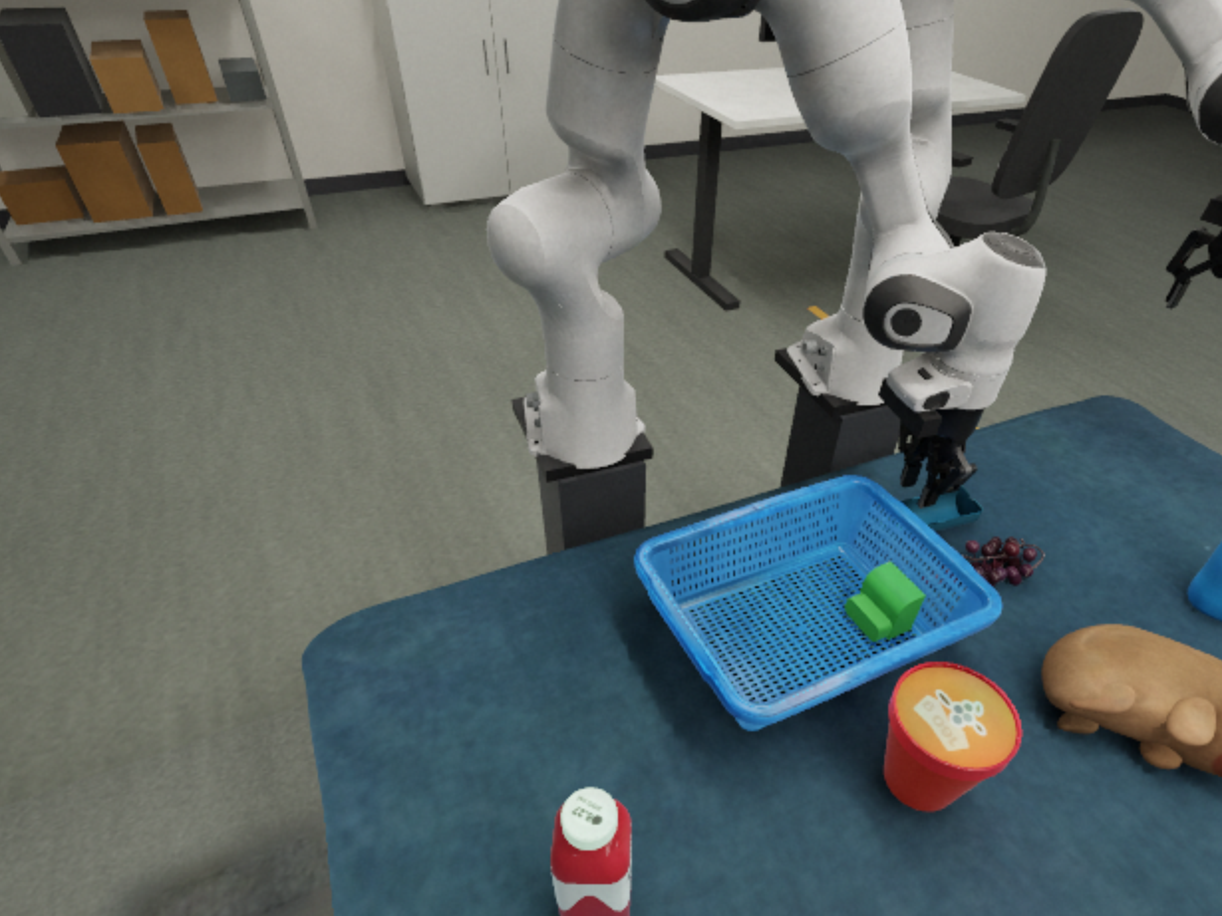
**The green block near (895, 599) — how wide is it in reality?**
around 8.3cm

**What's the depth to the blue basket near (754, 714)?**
around 66.9cm

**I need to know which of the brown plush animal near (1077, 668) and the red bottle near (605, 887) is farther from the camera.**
the brown plush animal

